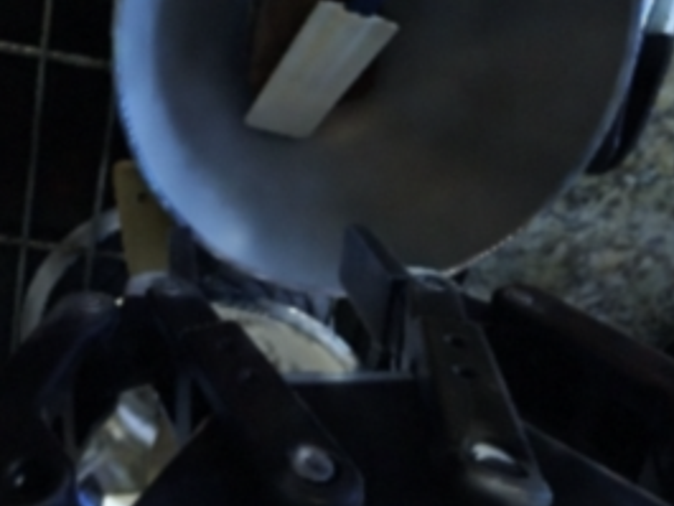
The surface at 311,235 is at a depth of 0.26m.
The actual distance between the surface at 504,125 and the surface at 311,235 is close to 0.10m.
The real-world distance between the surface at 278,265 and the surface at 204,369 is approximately 0.14m.
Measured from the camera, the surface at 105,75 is 0.29m away.
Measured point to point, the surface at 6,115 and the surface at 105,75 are 0.07m apart.
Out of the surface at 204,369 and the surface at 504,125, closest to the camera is the surface at 204,369.
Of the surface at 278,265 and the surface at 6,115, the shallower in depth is the surface at 278,265.
